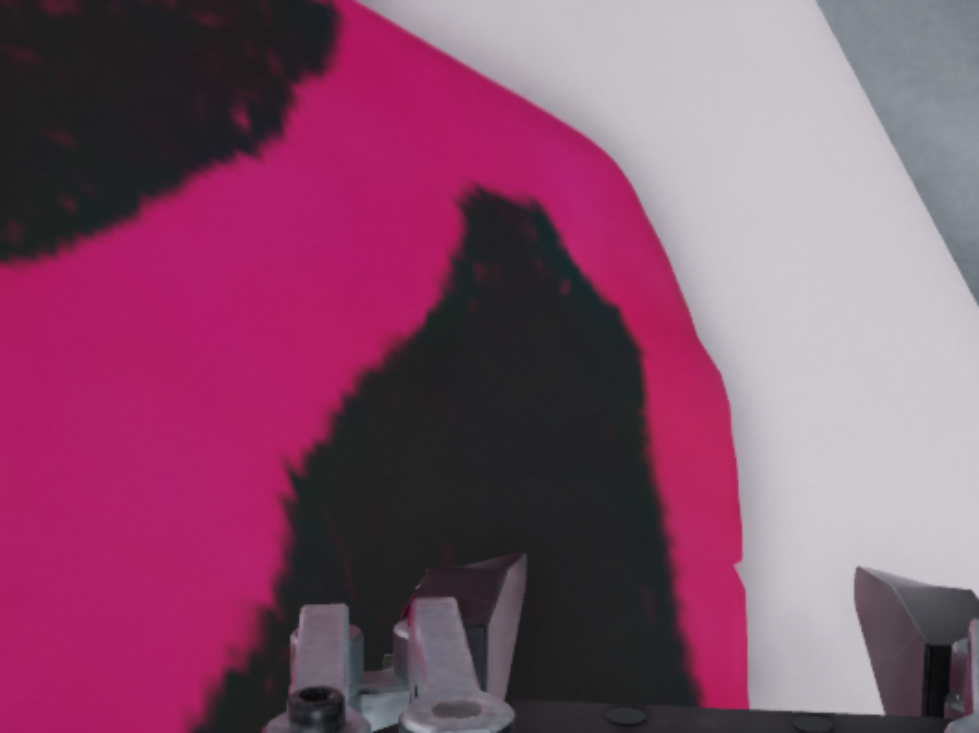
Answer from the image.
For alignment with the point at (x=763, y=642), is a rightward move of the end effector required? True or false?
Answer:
True
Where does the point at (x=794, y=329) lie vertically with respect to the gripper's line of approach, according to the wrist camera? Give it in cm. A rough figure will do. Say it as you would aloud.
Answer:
Up: four centimetres
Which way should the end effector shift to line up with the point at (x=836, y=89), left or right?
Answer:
Right
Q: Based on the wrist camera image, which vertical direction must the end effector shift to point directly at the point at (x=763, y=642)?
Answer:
Down
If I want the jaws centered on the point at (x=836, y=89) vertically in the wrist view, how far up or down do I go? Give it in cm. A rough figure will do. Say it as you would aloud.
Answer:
Up: ten centimetres
